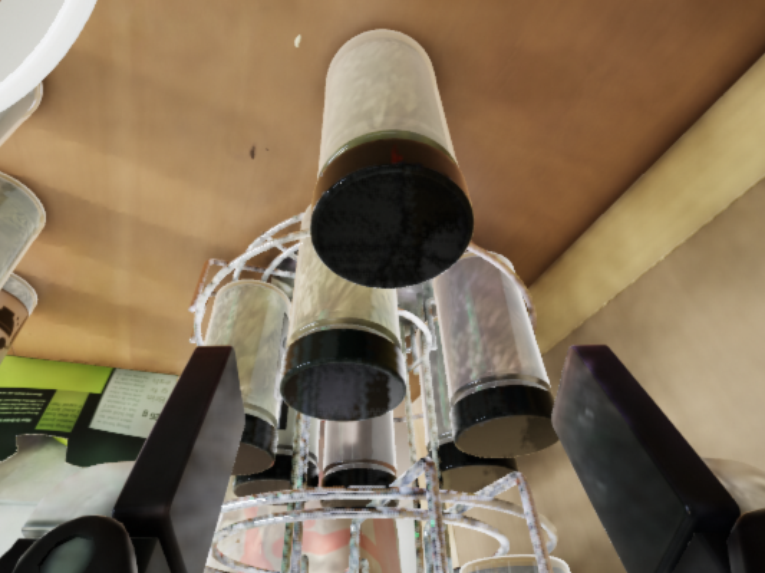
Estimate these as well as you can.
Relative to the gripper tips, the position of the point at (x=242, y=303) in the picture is higher.
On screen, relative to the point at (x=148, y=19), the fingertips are lower.
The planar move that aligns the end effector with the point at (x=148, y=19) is 84 millimetres to the left and 69 millimetres up.
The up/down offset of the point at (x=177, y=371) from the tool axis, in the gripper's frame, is 160 millimetres down.
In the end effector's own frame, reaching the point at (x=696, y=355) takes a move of 122 millimetres to the right, 44 millimetres down and 61 millimetres forward.
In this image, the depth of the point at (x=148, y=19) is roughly 166 millimetres.
